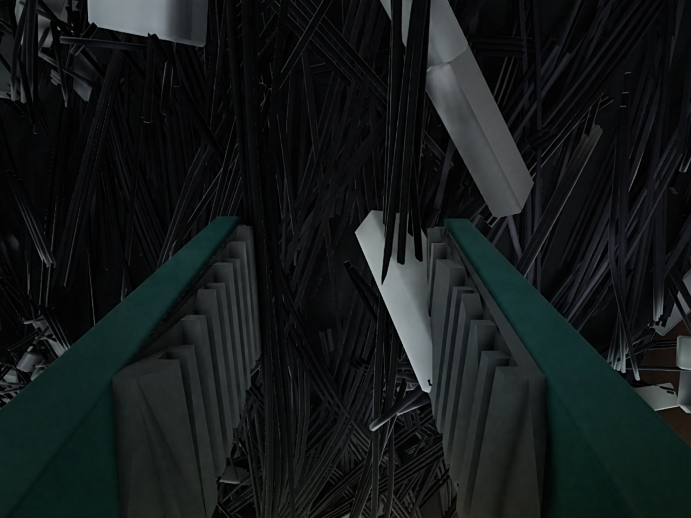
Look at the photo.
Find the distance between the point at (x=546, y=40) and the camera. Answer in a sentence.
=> The z-distance from the camera to the point at (x=546, y=40) is 0.085 metres.
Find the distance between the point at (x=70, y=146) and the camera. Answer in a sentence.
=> The z-distance from the camera to the point at (x=70, y=146) is 0.158 metres.
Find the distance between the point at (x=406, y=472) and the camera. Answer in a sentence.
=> The z-distance from the camera to the point at (x=406, y=472) is 0.166 metres.
